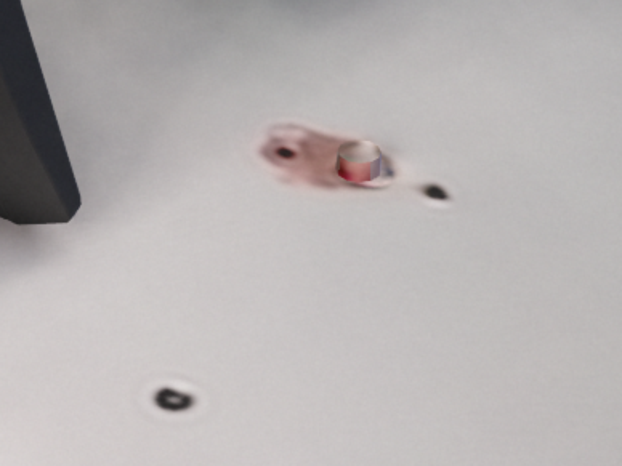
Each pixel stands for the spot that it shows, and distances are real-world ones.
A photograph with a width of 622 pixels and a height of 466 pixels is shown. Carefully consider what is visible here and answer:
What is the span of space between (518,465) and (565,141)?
0.07m

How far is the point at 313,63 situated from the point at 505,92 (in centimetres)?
2.6

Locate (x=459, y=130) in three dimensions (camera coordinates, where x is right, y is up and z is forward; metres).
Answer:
(0.019, 0.013, 0.535)

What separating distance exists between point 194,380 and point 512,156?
66mm

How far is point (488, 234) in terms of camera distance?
515mm

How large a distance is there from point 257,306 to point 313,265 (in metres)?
0.01

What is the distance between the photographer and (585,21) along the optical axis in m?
0.56

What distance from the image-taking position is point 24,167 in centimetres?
49.9

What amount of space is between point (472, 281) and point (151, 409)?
49mm

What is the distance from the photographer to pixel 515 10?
562 mm

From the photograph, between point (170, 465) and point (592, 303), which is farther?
point (592, 303)

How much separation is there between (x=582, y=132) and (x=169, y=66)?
56 mm

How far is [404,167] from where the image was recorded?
527 millimetres

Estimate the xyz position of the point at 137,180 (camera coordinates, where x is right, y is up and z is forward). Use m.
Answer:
(-0.022, 0.007, 0.522)

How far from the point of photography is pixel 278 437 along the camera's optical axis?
0.48 meters

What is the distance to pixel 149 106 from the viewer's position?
53.7cm

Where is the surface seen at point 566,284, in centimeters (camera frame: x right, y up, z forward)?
(3.2, -0.6, 50.6)

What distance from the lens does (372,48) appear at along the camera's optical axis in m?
0.55

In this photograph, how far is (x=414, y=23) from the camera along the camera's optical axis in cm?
55.8

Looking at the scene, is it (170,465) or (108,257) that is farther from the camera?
(108,257)
